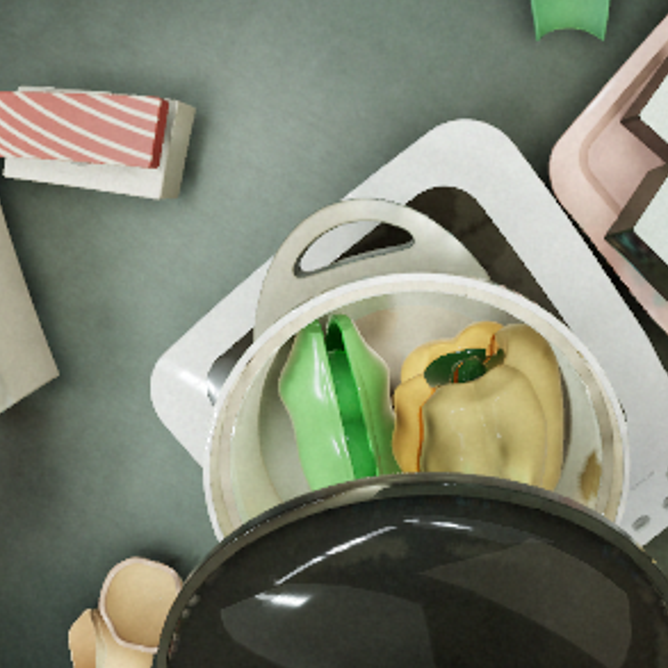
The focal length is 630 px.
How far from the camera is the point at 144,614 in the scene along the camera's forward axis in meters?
0.27

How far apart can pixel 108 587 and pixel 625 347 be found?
0.24 metres

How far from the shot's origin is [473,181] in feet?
0.64

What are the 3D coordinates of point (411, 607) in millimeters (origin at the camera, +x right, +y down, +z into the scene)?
(12, 45, 97)

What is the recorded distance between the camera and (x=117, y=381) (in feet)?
0.85

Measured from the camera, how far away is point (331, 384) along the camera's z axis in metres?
0.18

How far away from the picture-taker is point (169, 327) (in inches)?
9.86

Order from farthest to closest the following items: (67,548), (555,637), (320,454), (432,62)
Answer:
1. (67,548)
2. (432,62)
3. (320,454)
4. (555,637)

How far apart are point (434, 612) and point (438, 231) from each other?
0.296 feet

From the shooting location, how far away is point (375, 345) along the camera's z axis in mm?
204

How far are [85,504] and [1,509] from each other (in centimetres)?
5.3

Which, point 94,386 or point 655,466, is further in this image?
point 94,386

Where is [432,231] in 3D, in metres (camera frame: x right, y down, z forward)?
(0.024, -0.025, 0.151)

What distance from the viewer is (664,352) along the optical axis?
230mm

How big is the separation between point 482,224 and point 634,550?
123 mm

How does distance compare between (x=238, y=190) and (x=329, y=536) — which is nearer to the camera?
(x=329, y=536)

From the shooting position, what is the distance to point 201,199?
0.24m

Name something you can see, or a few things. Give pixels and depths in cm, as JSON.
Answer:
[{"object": "dark pot lid", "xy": [507, 614], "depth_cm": 9.6}, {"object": "eggshell", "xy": [85, 641], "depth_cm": 28.0}]
